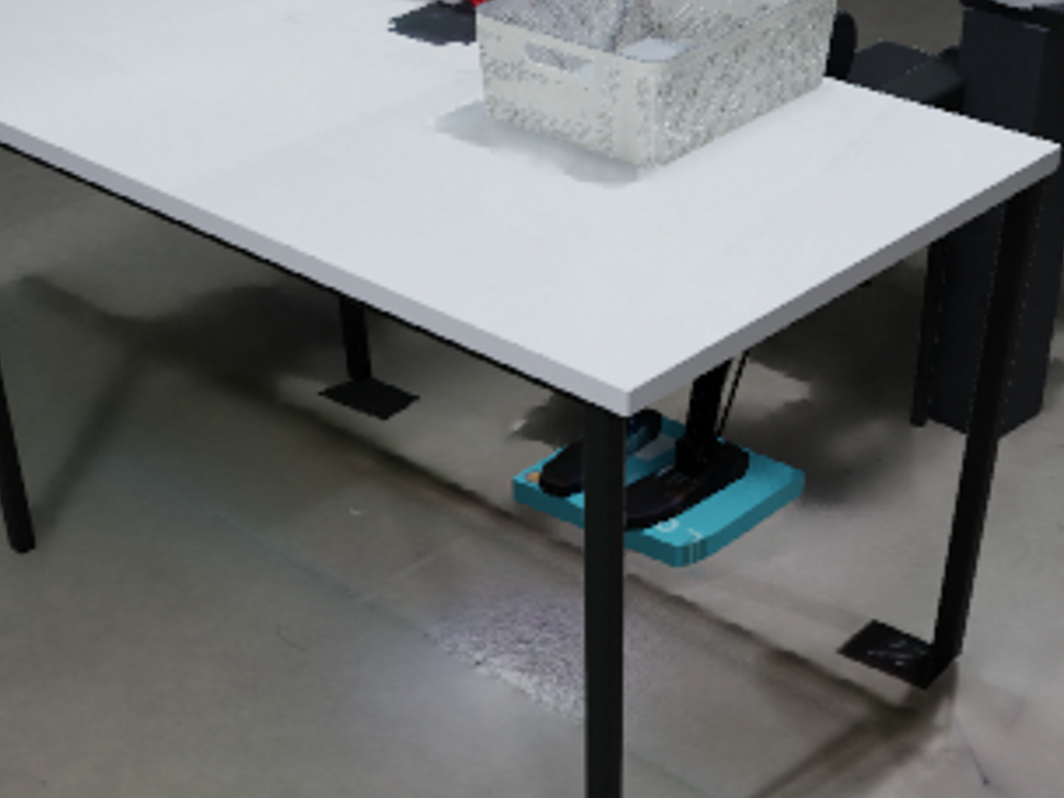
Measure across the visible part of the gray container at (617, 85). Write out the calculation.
True size ≈ 42.7 cm
Edge pixels: (476, 8), (814, 89)
Apparent size = √((814 - 476)² + (89 - 8)²) = 348 px
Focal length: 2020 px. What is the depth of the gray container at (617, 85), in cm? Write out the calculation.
Distance = focal length · true size / apparent size = 2020 · 42.7 / 348 = 247.9 cm
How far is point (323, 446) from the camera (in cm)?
334.8
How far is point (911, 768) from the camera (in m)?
2.636
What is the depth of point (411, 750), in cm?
270.7
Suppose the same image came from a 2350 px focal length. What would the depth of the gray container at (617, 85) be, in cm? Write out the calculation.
Distance = focal length · true size / apparent size = 2350 · 42.7 / 348 = 288.3 cm
